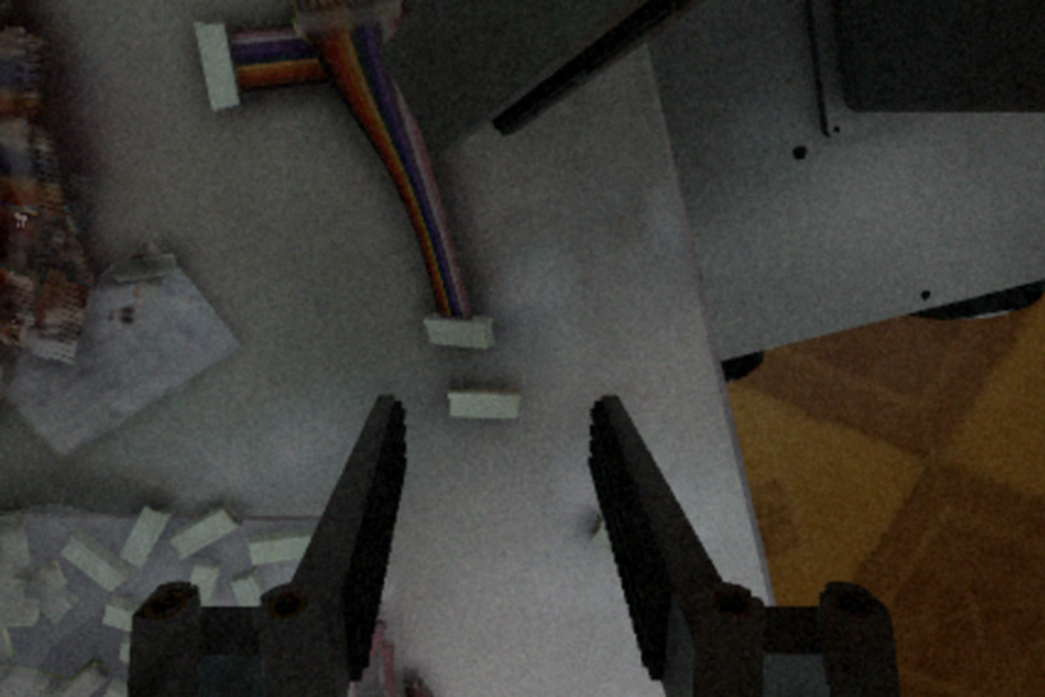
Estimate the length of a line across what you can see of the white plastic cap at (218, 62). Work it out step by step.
Real size ≈ 2.1 cm
Endpoints: (211, 24), (228, 107)
Size in pixels = √((228 - 211)² + (107 - 24)²) = 85 px
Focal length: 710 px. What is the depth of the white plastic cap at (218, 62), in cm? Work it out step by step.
Depth = focal length · real size / size in pixels = 710 · 2.1 / 85 = 17.5 cm
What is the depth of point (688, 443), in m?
0.226
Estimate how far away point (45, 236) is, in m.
0.192
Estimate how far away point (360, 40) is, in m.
0.181
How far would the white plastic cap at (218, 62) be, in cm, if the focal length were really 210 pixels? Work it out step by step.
Depth = focal length · real size / size in pixels = 210 · 2.1 / 85 = 5.2 cm
